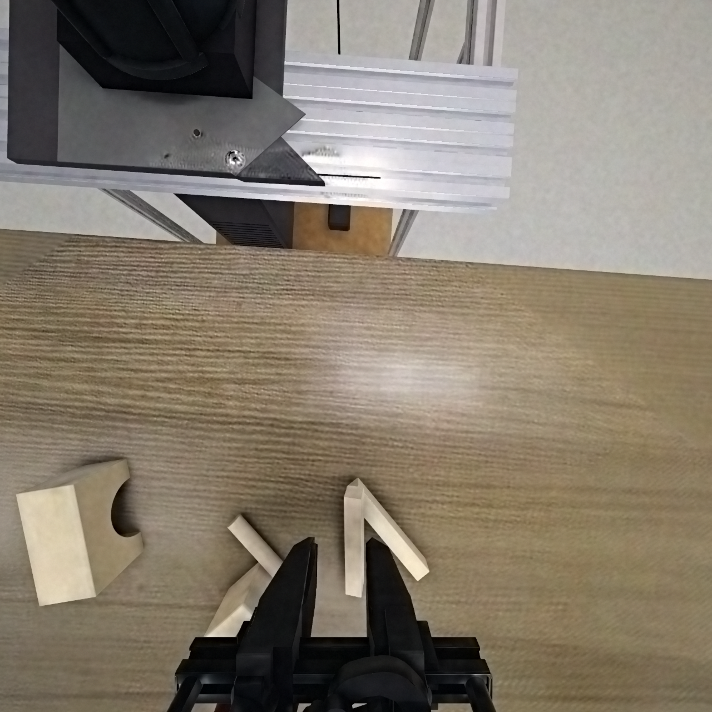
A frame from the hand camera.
(1) Depth check: which is nearer the camera, the wooden block seen at (x=58, y=534) or the point at (x=648, y=659)?
Solution: the wooden block seen at (x=58, y=534)
(2) Is the point at (x=467, y=15) nearer to the camera than the small wooden rod seen at (x=263, y=555), or the other way round?
Solution: the small wooden rod seen at (x=263, y=555)
(3) Distance of the point at (x=516, y=278) from the lens?
Solution: 15.2 cm
